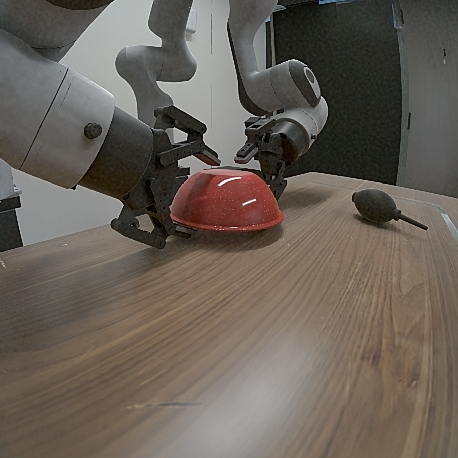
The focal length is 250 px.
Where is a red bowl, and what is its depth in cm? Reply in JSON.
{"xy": [224, 208], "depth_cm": 27.4}
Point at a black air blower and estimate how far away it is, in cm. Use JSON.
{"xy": [376, 209], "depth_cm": 33.1}
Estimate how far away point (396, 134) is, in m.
1.487
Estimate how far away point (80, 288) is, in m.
0.184
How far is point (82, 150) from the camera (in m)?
0.147
